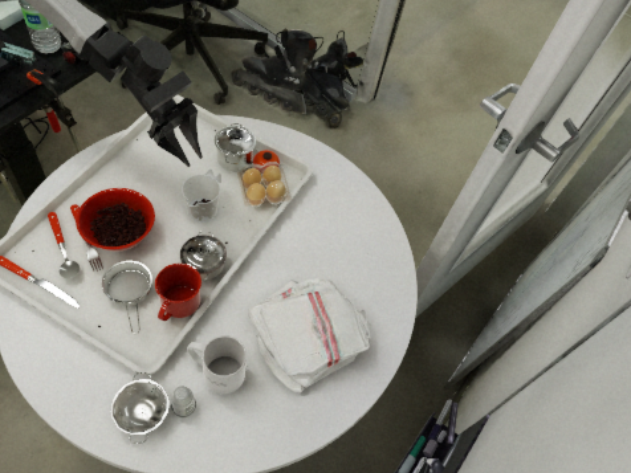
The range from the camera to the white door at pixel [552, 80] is 1.08 m.
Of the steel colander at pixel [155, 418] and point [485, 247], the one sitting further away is point [485, 247].
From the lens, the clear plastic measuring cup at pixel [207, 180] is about 1.31 m away.
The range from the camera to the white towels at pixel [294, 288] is 1.20 m.
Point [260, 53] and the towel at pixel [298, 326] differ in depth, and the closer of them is the towel at pixel [298, 326].
